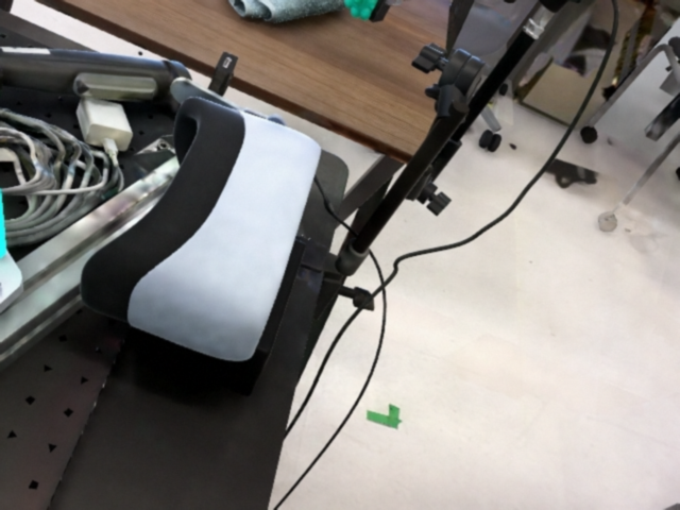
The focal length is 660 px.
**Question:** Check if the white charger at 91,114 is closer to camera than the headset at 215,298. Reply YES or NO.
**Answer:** NO

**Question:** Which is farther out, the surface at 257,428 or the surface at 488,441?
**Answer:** the surface at 488,441

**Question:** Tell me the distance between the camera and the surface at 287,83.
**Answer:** about 30.7 inches

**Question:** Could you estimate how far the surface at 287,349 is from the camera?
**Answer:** about 21.7 inches

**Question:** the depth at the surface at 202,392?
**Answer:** about 19.6 inches

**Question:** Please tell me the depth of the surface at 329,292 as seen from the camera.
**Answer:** about 25.1 inches

